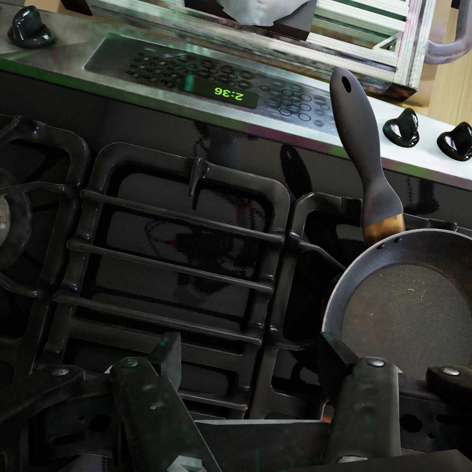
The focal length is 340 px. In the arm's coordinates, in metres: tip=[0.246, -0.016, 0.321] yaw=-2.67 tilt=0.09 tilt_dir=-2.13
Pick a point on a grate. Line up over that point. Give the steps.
Grate: pixel (255, 332)
Going straight down, the gripper lands at: (223, 289)
Offset right in the picture ≈ 0.030 m
Offset up in the picture ≈ -0.038 m
Picture right, in the arm's axes = (cos(yaw), sin(yaw)) = (cos(-2.67), sin(-2.67)) = (-0.891, -0.454)
Picture up, in the arm's axes = (-sin(yaw), cos(yaw)) = (0.454, -0.891)
Move = offset right × picture right + offset up × picture up = 0.030 × (-0.891, -0.454) + (-0.038) × (0.454, -0.891) = (-0.044, 0.020) m
Target = tip + move = (0.246, -0.016) + (-0.044, 0.020) = (0.202, 0.004) m
Distance to move = √((-0.044)² + 0.020²) = 0.048 m
Already lined up (within 0.02 m)? 0.048 ≥ 0.02, so no
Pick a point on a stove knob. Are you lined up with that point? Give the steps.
Stove knob: pixel (28, 27)
Going straight down, the gripper lands at: (223, 289)
Offset right in the picture ≈ -0.218 m
Offset up in the picture ≈ 0.293 m
Picture right, in the arm's axes = (cos(yaw), sin(yaw)) = (cos(-2.67), sin(-2.67)) = (-0.891, -0.454)
Picture up, in the arm's axes = (-sin(yaw), cos(yaw)) = (0.454, -0.891)
Move = offset right × picture right + offset up × picture up = -0.218 × (-0.891, -0.454) + 0.293 × (0.454, -0.891) = (0.327, -0.162) m
Target = tip + move = (0.246, -0.016) + (0.327, -0.162) = (0.573, -0.178) m
Distance to move = √(0.327² + (-0.162)²) = 0.365 m
Lined up (within 0.02 m)? 0.365 ≥ 0.02, so no
